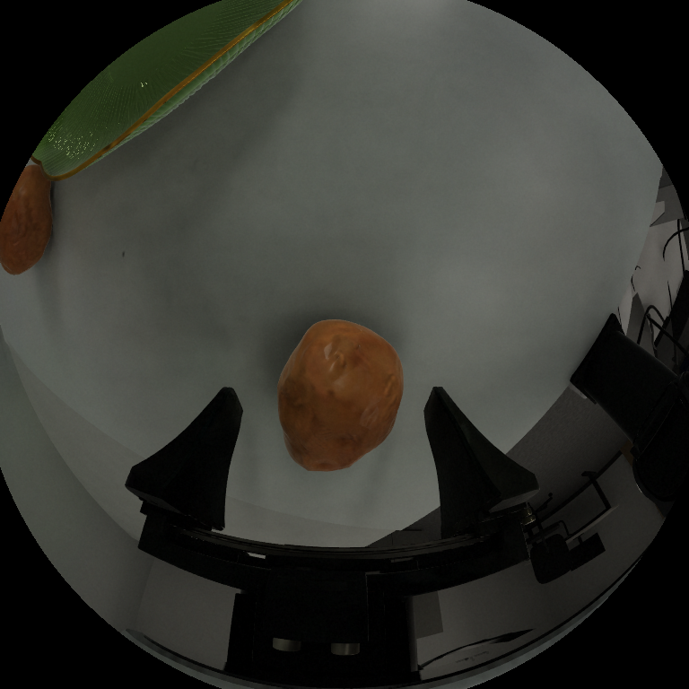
Q1. camera to the point at (71,404) distance pls
Measure in centimeters. Answer in JSON.
A1. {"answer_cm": 20}

Q2. What is the distance between the camera and the brown potato at (344,405) (centimeters)? Answer in JSON.
A2. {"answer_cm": 10}

Q3. What is the depth value of the point at (319,488) (centimeters)? Answer in JSON.
A3. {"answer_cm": 23}

Q4. What is the direct line distance between the point at (396,183) and the brown potato at (344,405) (centimeters)? Answer in JSON.
A4. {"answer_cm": 11}

Q5. What's the distance from my viewpoint to the point at (487,352) (centimeters)? Answer in JSON.
A5. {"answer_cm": 15}

Q6. Tell me how far into the scene the point at (297,254) sits, measured from the camera. Measure in centimeters. Answer in JSON.
A6. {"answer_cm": 12}

